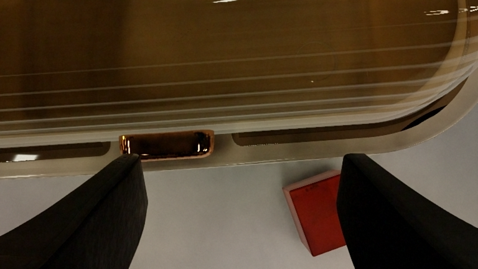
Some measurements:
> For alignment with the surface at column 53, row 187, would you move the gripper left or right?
Left.
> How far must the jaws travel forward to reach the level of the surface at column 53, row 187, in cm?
15.4 centimeters.
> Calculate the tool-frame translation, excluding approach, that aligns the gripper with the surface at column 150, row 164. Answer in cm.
Left: 4.5 centimeters and down: 2.9 centimeters.
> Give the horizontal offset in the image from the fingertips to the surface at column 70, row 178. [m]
Left: 0.153 meters.
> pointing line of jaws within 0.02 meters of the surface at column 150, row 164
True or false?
False.
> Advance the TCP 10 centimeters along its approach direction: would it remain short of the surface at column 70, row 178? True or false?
True.
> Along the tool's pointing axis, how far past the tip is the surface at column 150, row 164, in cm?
5.1 centimeters.
